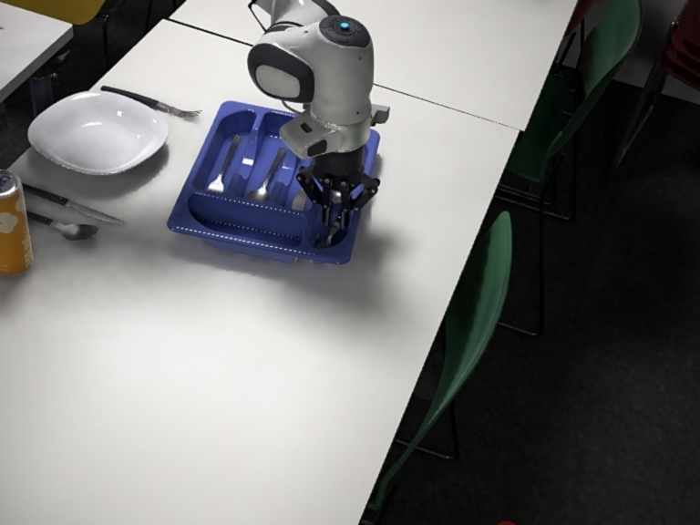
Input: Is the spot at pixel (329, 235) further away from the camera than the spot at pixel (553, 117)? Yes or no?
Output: No.
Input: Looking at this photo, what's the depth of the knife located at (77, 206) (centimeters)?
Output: About 155 centimeters.
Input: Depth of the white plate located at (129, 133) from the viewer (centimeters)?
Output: About 169 centimeters.
